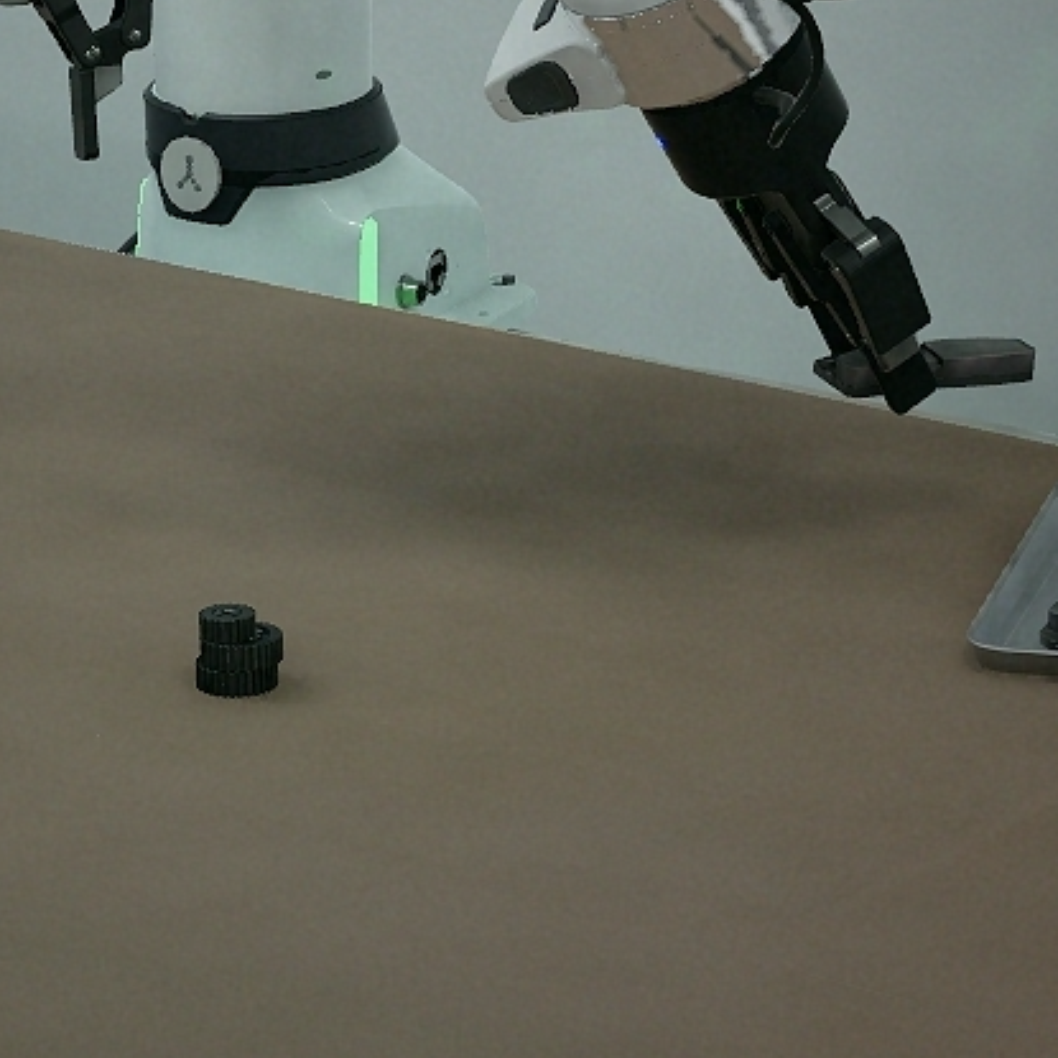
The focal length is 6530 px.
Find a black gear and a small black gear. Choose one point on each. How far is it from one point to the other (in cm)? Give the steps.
Black gear: pixel (230, 661), depth ≈ 254.5 cm
Small black gear: pixel (240, 620), depth ≈ 254.3 cm
Gap across the image ≈ 1.6 cm
Depth gap = 254.5 - 254.3 = 0.2 cm
Total distance = √(gap across the image² + depth gap²) = √(1.6² + 0.2²) = 1.6 cm
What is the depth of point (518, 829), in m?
2.403
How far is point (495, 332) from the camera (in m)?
3.020
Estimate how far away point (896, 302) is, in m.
2.600
